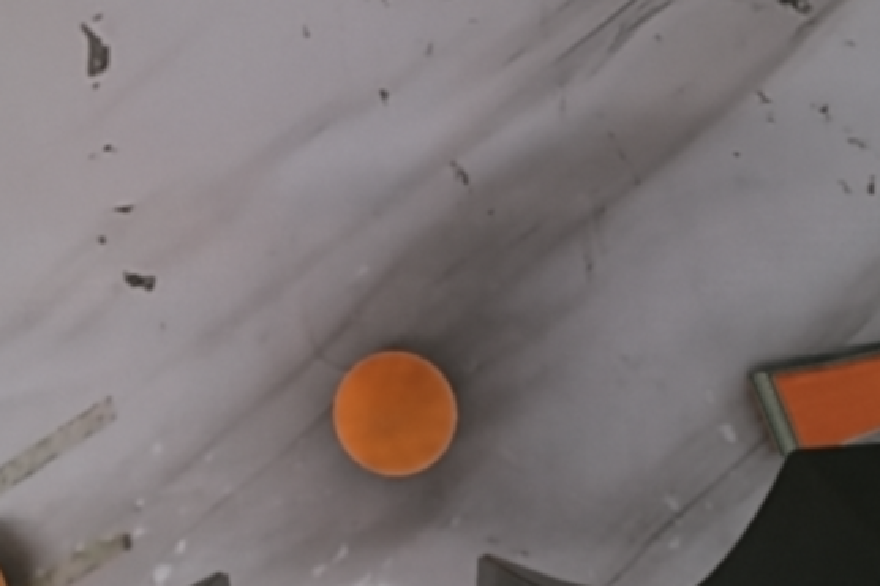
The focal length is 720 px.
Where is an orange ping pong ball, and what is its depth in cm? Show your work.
Position in the image: (411, 416)
Opposite edges: (333, 413), (456, 413)
Span in pixels = 456 - 333 = 123 px
Real span ≈ 3.9 cm
Depth = focal length · real span / span in pixels = 720 · 3.9 / 123 = 22.8 cm
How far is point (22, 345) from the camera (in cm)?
26.6
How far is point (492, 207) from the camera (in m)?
0.273
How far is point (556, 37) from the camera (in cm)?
28.7
